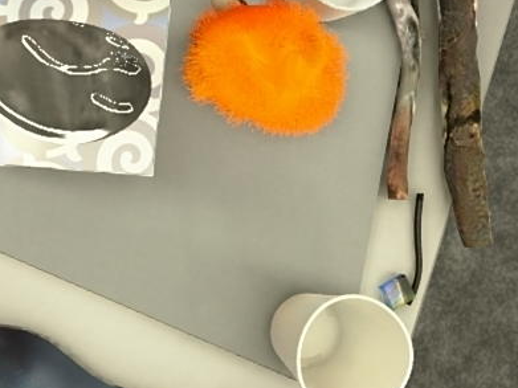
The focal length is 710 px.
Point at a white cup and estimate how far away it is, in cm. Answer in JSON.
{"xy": [326, 348], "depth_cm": 54.0}
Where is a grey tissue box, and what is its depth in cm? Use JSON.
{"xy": [20, 97], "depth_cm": 37.6}
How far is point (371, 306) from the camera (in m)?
0.472
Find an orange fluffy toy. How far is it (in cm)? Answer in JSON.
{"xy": [290, 70], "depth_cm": 46.2}
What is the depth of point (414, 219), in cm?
57.0
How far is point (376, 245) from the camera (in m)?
0.564
